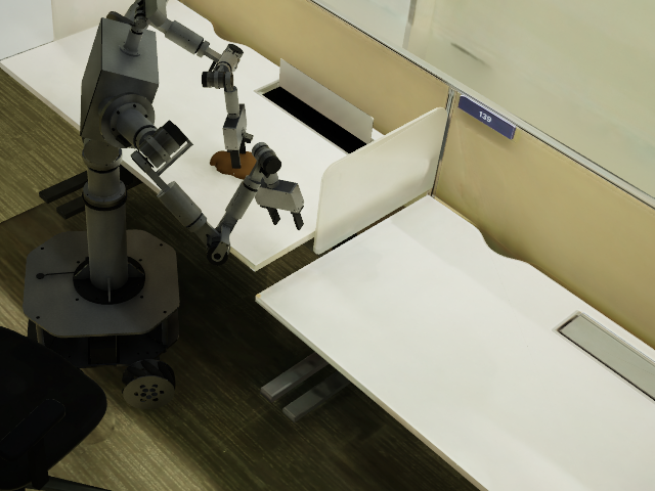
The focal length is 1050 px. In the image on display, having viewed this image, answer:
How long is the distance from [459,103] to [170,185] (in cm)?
103.8

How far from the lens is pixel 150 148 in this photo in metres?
2.826

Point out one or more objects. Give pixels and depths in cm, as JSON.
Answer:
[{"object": "grey cable hatch", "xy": [623, 352], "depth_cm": 318.9}, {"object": "blue number plate", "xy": [480, 116], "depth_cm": 335.6}]

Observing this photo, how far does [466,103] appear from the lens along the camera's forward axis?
11.084 feet

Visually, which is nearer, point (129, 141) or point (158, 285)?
point (129, 141)

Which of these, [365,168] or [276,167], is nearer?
[276,167]

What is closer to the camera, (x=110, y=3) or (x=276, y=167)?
(x=276, y=167)

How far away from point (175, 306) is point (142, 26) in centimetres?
104.3

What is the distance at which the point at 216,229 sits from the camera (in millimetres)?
3002

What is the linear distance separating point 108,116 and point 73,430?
2.901ft

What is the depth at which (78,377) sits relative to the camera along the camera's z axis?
121.03 inches

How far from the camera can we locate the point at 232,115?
332.3 centimetres

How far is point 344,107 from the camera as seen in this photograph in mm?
3681

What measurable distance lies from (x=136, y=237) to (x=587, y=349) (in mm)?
1682

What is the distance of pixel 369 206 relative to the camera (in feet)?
11.223

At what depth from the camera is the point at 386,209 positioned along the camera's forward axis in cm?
351.1

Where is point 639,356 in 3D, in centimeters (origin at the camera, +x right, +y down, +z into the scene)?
(94.2, 33.6, 318.3)

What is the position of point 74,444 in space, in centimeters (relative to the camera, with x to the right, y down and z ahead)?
(-70.6, 55.5, 293.6)
